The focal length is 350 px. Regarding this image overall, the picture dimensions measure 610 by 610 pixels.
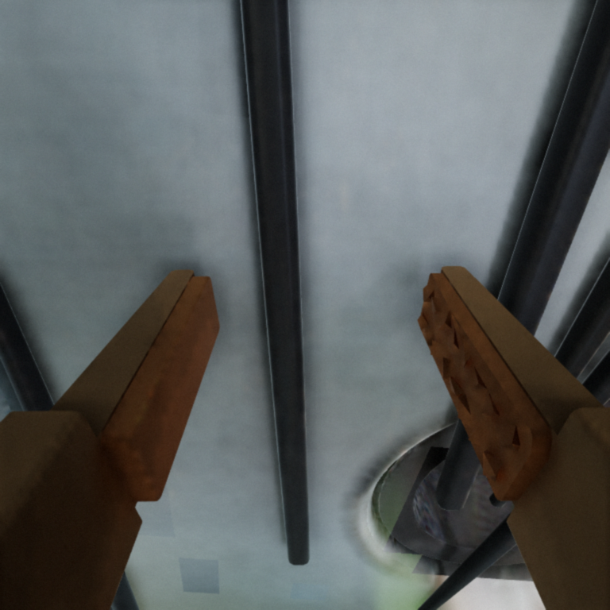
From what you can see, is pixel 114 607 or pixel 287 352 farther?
pixel 114 607

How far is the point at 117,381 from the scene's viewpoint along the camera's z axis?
1.60 inches

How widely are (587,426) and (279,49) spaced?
58mm

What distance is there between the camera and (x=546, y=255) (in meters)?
0.064

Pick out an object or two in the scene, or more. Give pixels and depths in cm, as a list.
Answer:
- black chopstick [270, 150]: 5.6 cm

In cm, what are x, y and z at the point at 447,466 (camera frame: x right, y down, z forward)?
(4.2, 4.7, 10.2)

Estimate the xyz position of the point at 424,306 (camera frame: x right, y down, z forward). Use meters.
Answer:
(0.023, 0.000, 0.066)

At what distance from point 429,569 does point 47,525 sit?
0.573ft

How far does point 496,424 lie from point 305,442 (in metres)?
0.063

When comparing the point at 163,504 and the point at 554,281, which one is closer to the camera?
the point at 554,281

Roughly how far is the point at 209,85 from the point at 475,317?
0.184 feet

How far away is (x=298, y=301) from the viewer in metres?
0.072

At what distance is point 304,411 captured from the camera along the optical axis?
8.9 centimetres

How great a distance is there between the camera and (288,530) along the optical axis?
0.116m

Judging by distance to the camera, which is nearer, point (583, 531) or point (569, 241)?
point (583, 531)

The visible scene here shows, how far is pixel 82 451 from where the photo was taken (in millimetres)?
32

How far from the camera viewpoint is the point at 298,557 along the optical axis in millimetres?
125

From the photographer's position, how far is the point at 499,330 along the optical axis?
0.047m
